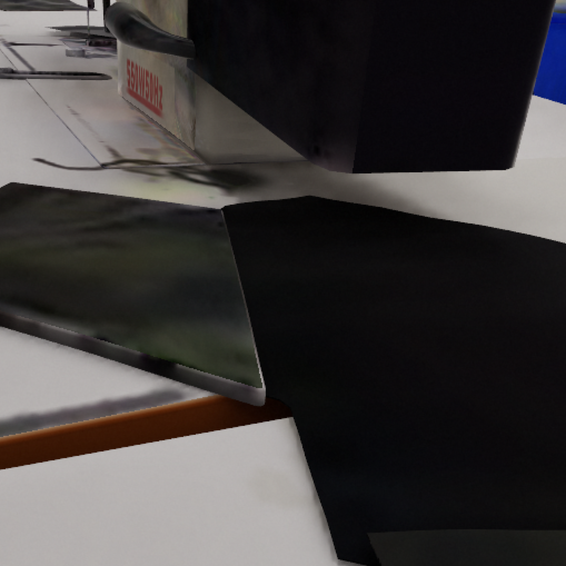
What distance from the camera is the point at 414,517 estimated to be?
195 millimetres

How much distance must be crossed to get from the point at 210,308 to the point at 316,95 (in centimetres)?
10.8

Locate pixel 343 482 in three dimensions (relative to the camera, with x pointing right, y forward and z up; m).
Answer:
(0.016, 0.207, -0.053)

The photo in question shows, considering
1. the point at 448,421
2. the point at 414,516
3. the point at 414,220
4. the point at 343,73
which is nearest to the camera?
the point at 414,516

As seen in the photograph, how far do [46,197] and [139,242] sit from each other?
0.078 meters

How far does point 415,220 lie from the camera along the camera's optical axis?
16.51 inches

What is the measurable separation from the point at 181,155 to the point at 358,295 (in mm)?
227

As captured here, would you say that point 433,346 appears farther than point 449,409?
Yes

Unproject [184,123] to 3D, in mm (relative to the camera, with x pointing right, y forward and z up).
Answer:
(-60, 501, 96)

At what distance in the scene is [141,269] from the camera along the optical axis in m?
0.323

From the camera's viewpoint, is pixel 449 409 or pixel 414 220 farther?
pixel 414 220

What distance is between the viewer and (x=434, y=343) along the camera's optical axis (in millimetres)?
290

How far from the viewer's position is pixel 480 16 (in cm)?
34.0

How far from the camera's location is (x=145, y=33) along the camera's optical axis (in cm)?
45.1

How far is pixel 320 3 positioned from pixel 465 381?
163 millimetres

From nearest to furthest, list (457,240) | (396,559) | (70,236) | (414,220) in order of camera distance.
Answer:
(396,559)
(70,236)
(457,240)
(414,220)

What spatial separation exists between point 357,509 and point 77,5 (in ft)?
4.059

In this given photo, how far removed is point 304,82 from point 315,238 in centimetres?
7.3

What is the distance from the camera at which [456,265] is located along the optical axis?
0.366 metres

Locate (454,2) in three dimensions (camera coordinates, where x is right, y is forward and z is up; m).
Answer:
(0.068, 0.332, 0.111)

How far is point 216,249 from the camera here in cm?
35.1

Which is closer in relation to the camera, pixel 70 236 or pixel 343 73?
pixel 343 73

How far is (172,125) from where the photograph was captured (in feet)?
1.710
